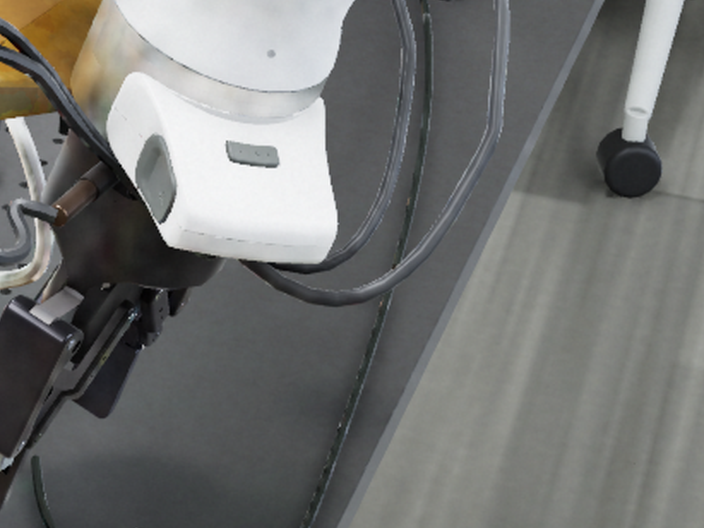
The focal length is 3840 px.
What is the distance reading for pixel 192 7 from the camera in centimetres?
137.5

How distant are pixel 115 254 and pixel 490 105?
0.151 m

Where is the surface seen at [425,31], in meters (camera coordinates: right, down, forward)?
(0.040, -0.126, 2.091)

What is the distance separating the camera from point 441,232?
142.8cm

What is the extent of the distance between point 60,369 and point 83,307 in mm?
26

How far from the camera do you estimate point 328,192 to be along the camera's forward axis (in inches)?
54.93

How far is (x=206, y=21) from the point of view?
1375mm

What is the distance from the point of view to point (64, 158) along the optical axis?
1.446 meters

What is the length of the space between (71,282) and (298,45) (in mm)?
137

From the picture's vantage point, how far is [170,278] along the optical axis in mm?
1445

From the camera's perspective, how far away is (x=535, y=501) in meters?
3.394

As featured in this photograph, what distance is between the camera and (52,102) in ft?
4.566

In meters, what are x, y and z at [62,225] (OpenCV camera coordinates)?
(-0.104, -0.014, 1.382)

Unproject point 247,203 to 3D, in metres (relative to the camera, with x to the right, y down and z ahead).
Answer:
(-0.037, -0.022, 1.373)

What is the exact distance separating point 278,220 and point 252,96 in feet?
0.156

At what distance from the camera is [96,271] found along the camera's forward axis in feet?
4.729
